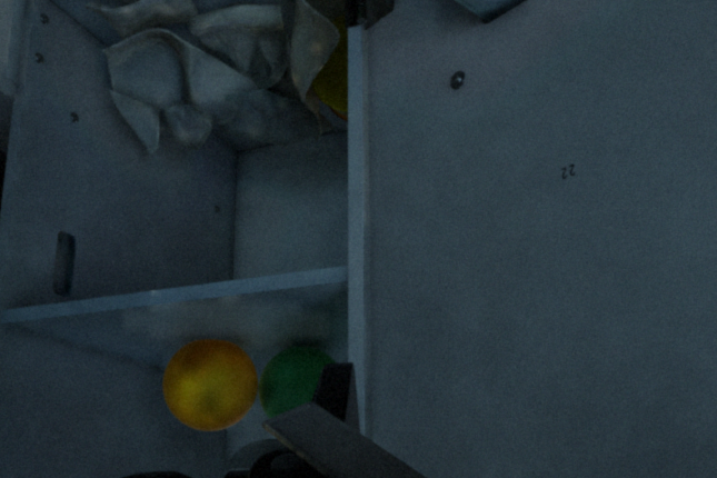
The orange ball located at (208, 369) and the white cloth located at (268, 73): which of them is farther from the lens?
white cloth
Grasp planning: width of the orange ball located at (208, 369), in meters? Just the number.
0.064
